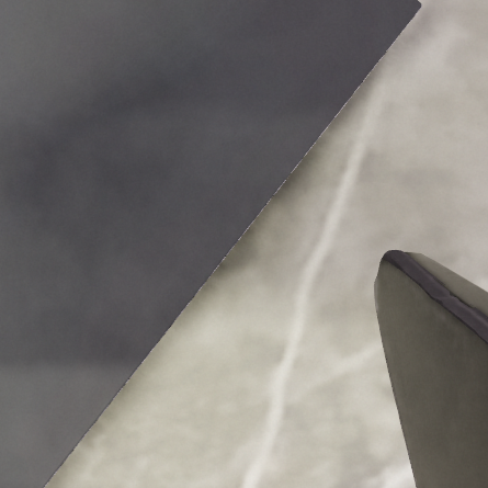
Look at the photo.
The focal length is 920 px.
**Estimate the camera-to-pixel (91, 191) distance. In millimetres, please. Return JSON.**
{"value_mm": 191}

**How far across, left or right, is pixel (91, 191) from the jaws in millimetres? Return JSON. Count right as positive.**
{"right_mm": -9}

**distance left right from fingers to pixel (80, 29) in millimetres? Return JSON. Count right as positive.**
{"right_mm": -10}

